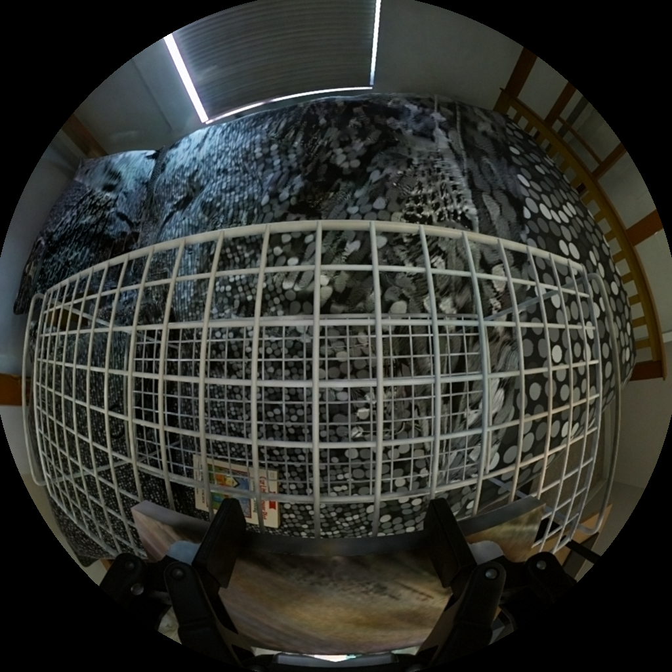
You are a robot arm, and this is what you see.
The distance between the camera and the white wire shelf rack @ (x=422, y=229) comes out to 11.1 cm.
The distance between the camera and pixel (x=389, y=451) comes out to 38.8 cm.
The distance between the camera and pixel (x=81, y=309) comes out to 10.7 cm.
The distance between the camera and pixel (x=386, y=315) comes out to 29.8 cm.
The distance between the camera and pixel (x=415, y=302) comes out to 45.0 cm.
The distance between the camera and pixel (x=131, y=377) comes out to 9.8 cm.
In terms of distance to the camera, between pixel (x=542, y=206) and pixel (x=159, y=415) the larger belongs to pixel (x=542, y=206).
